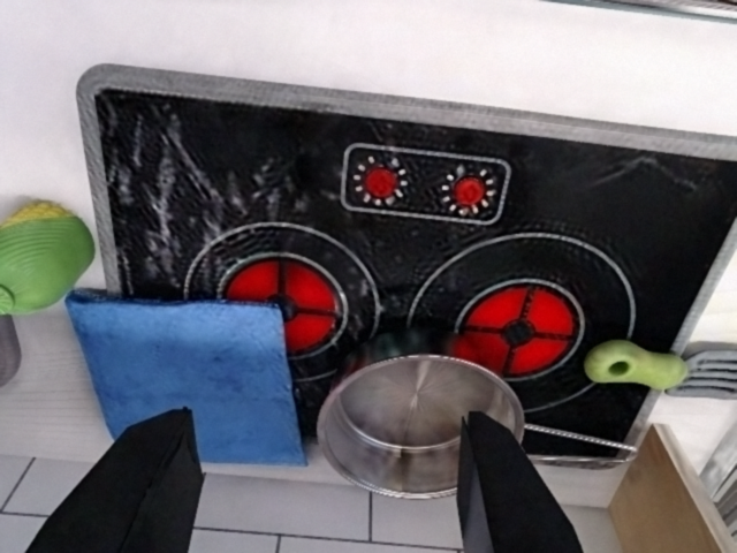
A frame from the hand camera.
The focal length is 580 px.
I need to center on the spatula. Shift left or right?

right

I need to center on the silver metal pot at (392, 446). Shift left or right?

right

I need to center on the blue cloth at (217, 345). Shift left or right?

left

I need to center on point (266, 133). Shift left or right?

left

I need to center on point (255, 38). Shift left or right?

left

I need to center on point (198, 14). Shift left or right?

left

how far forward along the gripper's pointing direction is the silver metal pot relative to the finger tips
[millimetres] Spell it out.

one hundred fifty-five millimetres

